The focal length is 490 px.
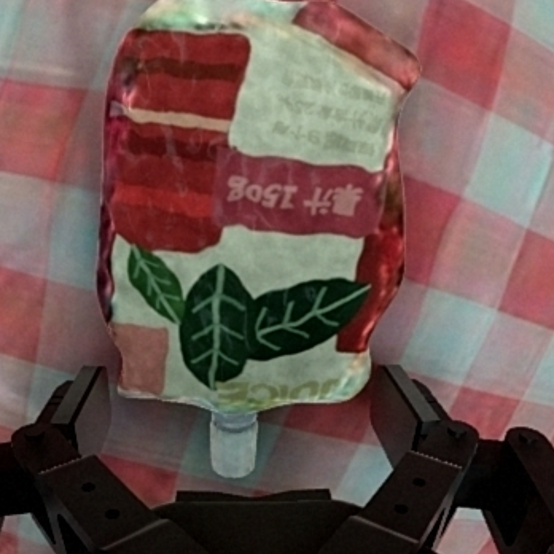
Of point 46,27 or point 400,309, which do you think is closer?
point 46,27

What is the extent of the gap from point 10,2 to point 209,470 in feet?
0.572

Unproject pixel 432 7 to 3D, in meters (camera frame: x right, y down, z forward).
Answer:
(0.050, -0.084, 0.133)

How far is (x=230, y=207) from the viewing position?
0.119 m

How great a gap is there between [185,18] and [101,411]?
0.365ft

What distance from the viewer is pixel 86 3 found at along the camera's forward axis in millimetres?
122

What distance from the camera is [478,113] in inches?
5.64

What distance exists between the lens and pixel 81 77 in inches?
5.03

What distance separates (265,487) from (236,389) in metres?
0.059

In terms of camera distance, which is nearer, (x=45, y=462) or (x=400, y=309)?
(x=45, y=462)

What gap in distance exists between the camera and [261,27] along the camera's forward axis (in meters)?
0.106

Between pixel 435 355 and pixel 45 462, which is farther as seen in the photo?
pixel 435 355

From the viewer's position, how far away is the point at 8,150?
0.131 meters

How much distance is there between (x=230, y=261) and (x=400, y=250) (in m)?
0.048

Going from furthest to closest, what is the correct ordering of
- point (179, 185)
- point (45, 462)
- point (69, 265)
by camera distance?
point (69, 265) → point (179, 185) → point (45, 462)

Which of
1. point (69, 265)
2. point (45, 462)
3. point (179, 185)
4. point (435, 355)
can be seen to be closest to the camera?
point (45, 462)

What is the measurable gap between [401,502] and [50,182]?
128 mm

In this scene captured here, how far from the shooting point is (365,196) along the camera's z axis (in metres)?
0.125

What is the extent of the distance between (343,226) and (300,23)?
52 mm

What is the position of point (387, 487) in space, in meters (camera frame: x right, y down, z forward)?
(0.021, 0.039, 0.083)

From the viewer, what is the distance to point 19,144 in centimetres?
13.1

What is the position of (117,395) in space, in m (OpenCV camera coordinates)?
(-0.054, 0.040, 0.156)

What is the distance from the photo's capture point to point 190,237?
0.123 m
